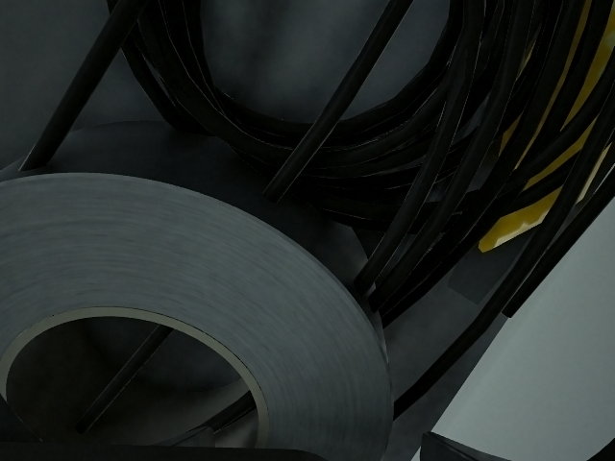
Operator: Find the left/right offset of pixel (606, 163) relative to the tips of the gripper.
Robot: 92 mm right
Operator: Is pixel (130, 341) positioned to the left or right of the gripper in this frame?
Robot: Left
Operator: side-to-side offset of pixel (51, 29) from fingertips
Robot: 80 mm left
